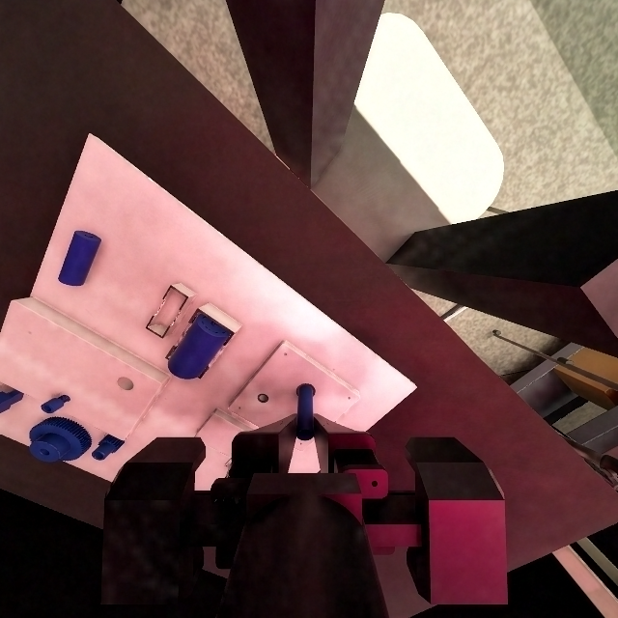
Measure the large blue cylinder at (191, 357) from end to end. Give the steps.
Real size: about 6.2 cm
Opposite edges: (179, 377), (215, 322)
Size in pixels = sqrt((215 - 179)^2 + (377 - 322)^2) = 66 px
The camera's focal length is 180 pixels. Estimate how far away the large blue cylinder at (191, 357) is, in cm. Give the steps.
Depth = focal length * real size / size in pixels = 180 * 6.2 / 66 = 16.9 cm
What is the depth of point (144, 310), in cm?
18.4
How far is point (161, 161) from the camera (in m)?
0.152
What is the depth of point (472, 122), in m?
0.542
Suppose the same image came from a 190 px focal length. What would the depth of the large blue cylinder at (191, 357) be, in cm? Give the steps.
Depth = focal length * real size / size in pixels = 190 * 6.2 / 66 = 17.8 cm
